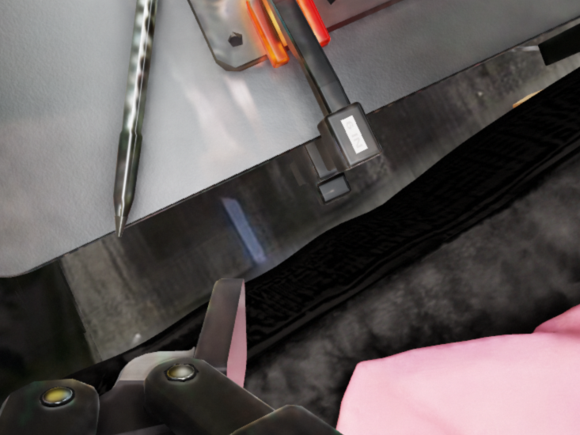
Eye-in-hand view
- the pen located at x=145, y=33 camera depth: 33.9 cm
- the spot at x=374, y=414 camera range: 34.0 cm
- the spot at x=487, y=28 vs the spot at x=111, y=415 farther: the spot at x=487, y=28
